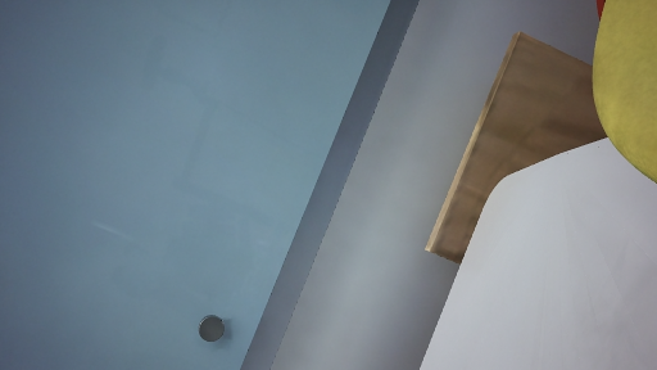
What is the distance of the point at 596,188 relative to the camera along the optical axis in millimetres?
463

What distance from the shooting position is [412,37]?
710 mm

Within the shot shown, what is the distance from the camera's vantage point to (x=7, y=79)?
61.0 centimetres

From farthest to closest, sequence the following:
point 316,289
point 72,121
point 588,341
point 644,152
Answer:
point 316,289 > point 72,121 > point 588,341 > point 644,152

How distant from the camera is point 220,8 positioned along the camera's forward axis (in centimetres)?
64.6

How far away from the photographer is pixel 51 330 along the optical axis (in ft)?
1.997

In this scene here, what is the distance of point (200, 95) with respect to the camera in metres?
0.640

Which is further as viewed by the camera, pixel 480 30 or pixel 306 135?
pixel 480 30

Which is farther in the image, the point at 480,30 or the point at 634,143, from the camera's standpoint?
the point at 480,30

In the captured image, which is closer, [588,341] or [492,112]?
[588,341]

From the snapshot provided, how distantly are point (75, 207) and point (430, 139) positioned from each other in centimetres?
36.5

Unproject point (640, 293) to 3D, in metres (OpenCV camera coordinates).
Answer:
(0.177, 0.061, 0.374)

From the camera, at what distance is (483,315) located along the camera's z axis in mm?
550

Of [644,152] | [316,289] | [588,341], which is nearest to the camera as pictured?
[644,152]

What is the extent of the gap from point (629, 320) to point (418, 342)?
0.345 metres

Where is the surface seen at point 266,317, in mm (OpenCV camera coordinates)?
(-62, 133, 659)

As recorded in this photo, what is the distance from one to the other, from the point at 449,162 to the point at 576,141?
0.130 meters

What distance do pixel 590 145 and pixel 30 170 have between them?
487mm

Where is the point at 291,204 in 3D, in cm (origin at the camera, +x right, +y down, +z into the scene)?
(-3.6, 2.0, 65.1)

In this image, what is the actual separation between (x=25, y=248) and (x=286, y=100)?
28.1 centimetres

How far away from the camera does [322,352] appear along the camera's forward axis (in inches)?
26.80

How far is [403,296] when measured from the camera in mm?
698

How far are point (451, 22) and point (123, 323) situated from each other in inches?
18.02
